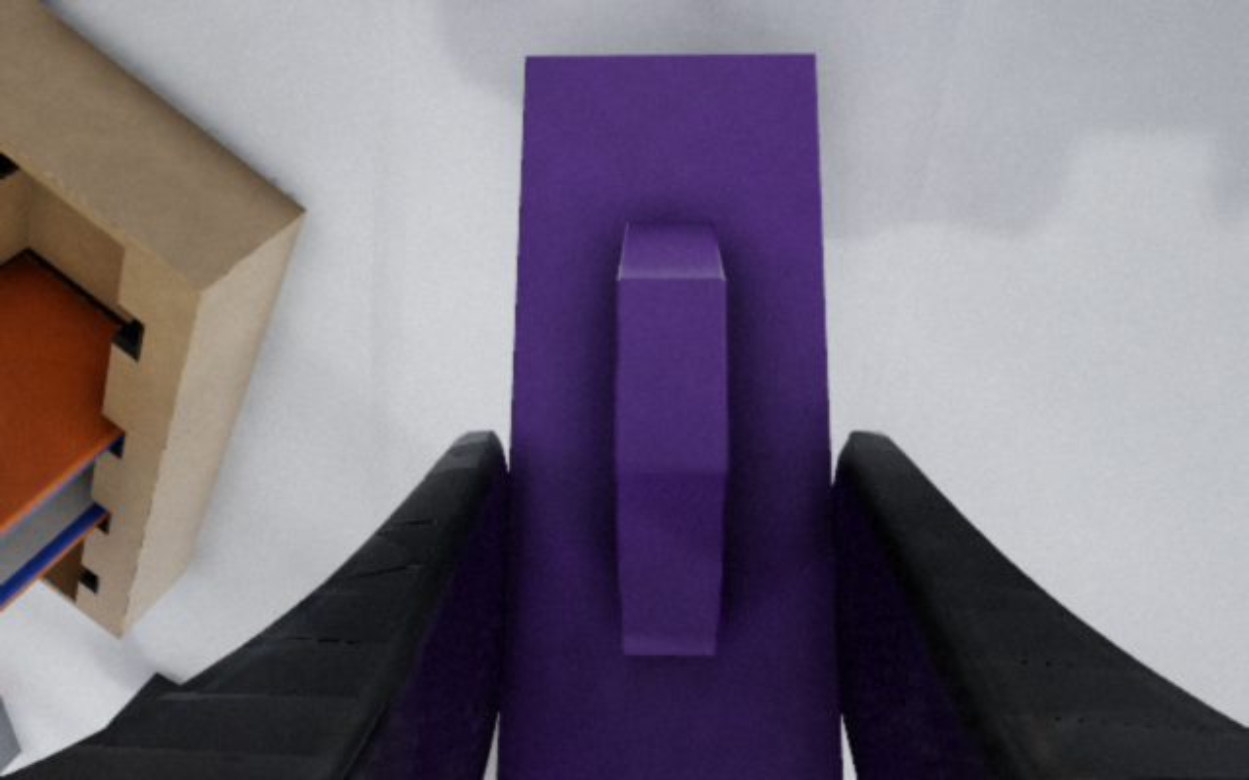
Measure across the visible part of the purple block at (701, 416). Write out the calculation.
Actual size ~ 3.5 cm
Edge pixels: (511, 416), (829, 416)
Size in the image = 829 - 511 = 318 px
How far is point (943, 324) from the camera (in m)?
0.164
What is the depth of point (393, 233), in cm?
20.8
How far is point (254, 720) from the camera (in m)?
0.069
